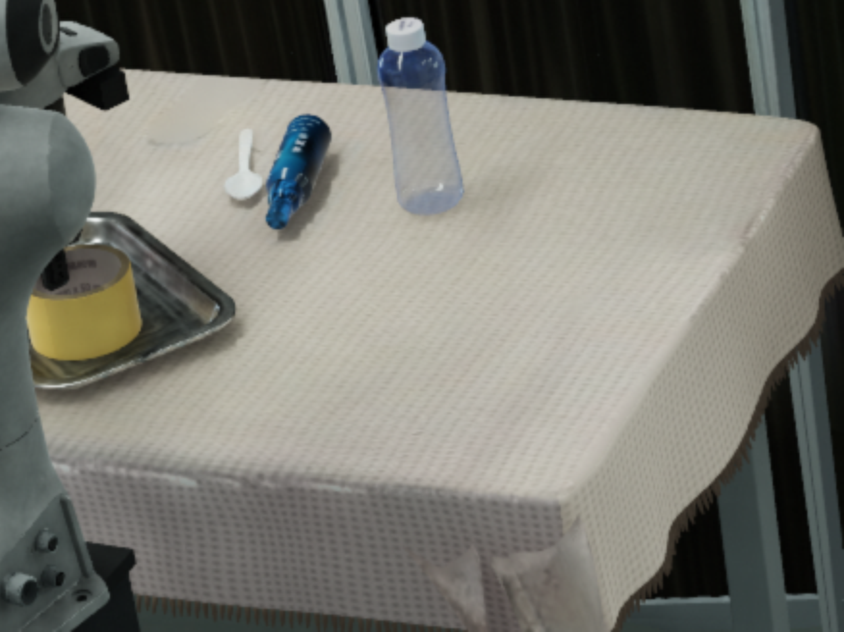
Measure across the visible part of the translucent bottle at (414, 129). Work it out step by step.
Actual size ~ 5.1 cm
Opposite edges: (389, 133), (450, 124)
Size in pixels = sqrt((450 - 389)**2 + (133 - 124)**2) = 62 px
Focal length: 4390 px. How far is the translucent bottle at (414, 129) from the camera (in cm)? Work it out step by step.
Distance = focal length * actual size / size in pixels = 4390 * 5.1 / 62 = 361.1 cm
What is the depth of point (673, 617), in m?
4.324
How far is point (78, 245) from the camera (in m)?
3.588
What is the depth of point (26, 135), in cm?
304.5
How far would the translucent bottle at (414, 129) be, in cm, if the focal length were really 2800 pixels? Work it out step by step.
Distance = focal length * actual size / size in pixels = 2800 * 5.1 / 62 = 230.3 cm
